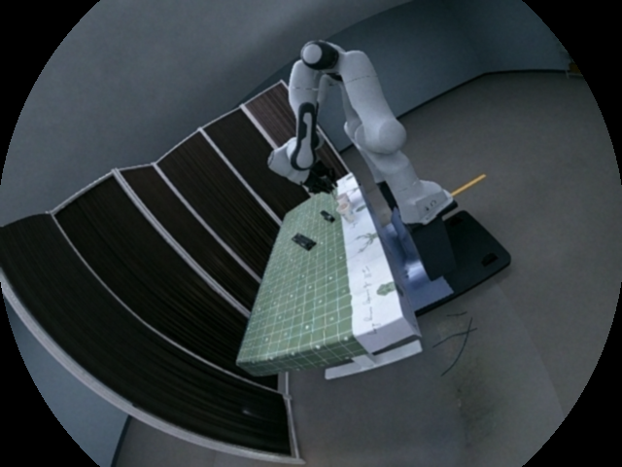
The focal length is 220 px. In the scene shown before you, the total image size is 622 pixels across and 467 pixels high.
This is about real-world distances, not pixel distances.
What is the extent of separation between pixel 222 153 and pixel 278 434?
2.066 meters

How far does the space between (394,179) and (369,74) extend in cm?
35.0

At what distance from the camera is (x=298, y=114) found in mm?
668

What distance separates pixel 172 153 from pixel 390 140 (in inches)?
65.60

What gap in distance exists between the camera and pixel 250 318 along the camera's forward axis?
96.4cm

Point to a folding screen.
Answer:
[129,316]

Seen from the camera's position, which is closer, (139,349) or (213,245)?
(139,349)

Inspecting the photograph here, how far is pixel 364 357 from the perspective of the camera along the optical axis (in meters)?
0.954

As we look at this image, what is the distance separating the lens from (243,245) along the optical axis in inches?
70.95

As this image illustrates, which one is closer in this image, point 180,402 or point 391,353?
point 180,402

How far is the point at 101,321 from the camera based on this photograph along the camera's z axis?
498 mm

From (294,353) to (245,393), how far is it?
1.901ft

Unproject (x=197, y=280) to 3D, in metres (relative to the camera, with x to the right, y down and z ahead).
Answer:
(-0.679, 0.283, 1.158)

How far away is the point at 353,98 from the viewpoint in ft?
1.869

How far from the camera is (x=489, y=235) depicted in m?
1.021

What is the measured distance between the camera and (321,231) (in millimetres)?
1207

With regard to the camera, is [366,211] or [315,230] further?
[315,230]

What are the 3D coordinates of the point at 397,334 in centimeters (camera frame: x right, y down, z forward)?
(24.7, 28.9, 54.4)
